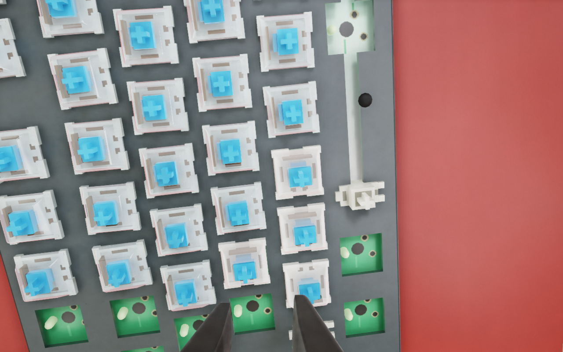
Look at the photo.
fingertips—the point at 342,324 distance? 4.3 cm.
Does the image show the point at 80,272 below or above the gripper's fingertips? Above.
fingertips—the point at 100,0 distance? 9.6 cm.
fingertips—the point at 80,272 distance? 6.2 cm.
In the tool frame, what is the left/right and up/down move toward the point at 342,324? Right by 2.6 cm, down by 2.6 cm.
